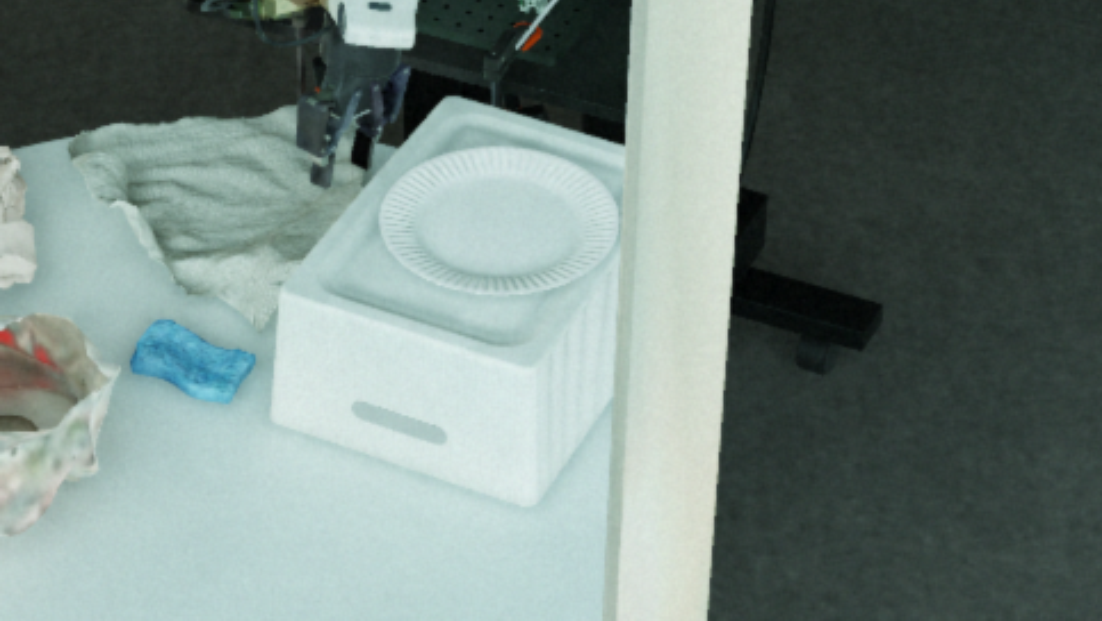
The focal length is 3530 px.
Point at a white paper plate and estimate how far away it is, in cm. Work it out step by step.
Pixel: (462, 238)
Endpoints: (378, 220), (618, 220)
Size in pixels = 618 − 378 = 240 px
True size ≈ 22.9 cm
Depth = focal length × true size ÷ size in pixels = 3530 × 22.9 ÷ 240 = 336.8 cm
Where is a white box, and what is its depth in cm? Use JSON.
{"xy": [436, 407], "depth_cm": 327.6}
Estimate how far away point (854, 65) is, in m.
5.196
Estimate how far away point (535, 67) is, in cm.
367.3
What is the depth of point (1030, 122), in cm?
510.4
